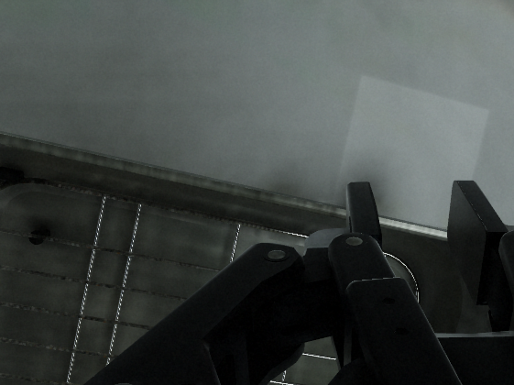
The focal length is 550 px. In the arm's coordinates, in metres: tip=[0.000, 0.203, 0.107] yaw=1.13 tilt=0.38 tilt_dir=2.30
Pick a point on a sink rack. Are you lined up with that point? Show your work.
Sink rack: pixel (17, 179)
Going straight down, the gripper lands at: (374, 198)
Error right in the picture ≈ -0.205 m
Error up in the picture ≈ 0.001 m
Picture right, in the arm's axes = (cos(yaw), sin(yaw)) = (cos(1.13), sin(1.13)) = (0.427, 0.904)
Picture up, in the arm's axes = (-sin(yaw), cos(yaw)) = (-0.904, 0.427)
Move = error right · picture right + error up · picture up = -0.205 · (0.427, 0.904) + 0.001 · (-0.904, 0.427) = (-0.088, -0.185) m
New position = tip + move = (0.000, 0.203) + (-0.088, -0.185) = (-0.088, 0.018) m
Distance to move = √((-0.088)² + (-0.185)²) = 0.205 m
Lined up (within 0.02 m)? 0.205 ≥ 0.02, so no
